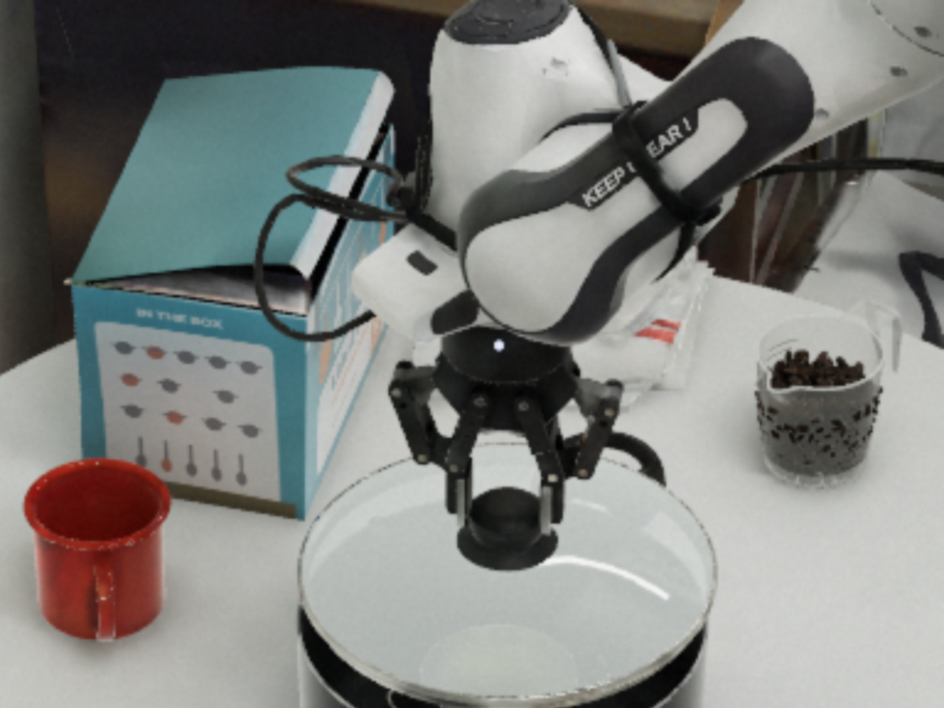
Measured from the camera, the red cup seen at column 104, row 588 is 3.35 meters away.
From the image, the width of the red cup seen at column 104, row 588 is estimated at 0.08 meters.
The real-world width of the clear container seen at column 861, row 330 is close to 0.07 meters.
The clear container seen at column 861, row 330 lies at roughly 3.50 meters from the camera.
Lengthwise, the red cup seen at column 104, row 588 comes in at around 0.12 meters.
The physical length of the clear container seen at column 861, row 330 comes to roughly 0.11 meters.
